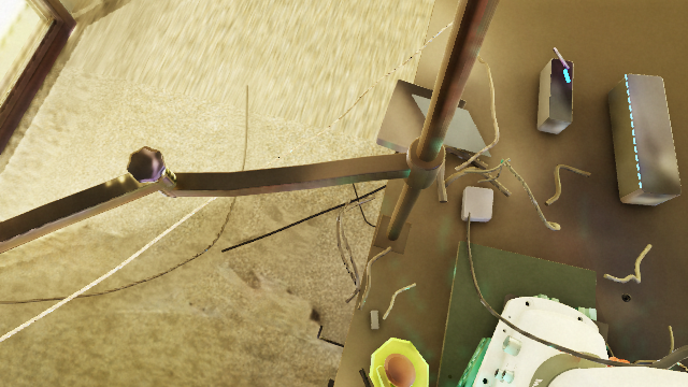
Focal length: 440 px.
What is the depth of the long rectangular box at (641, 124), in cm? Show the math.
Actual size ≈ 24.0 cm
Endpoints: (636, 74), (651, 205)
Size in the image = sqrt((651 - 636)^2 + (205 - 74)^2) = 132 px
Distance = focal length * actual size / size in the image = 440 * 24.0 / 132 = 80.0 cm
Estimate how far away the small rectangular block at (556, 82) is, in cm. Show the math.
Actual size ≈ 15.5 cm
Endpoints: (553, 133), (558, 51)
Size in the image = sqrt((558 - 553)^2 + (133 - 51)^2) = 82 px
Distance = focal length * actual size / size in the image = 440 * 15.5 / 82 = 83.2 cm
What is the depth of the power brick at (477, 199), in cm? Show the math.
Actual size ≈ 6.0 cm
Endpoints: (476, 221), (478, 187)
Size in the image = sqrt((478 - 476)^2 + (221 - 187)^2) = 34 px
Distance = focal length * actual size / size in the image = 440 * 6.0 / 34 = 77.6 cm
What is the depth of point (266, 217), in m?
1.541
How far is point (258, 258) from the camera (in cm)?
149.2
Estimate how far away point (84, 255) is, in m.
1.490
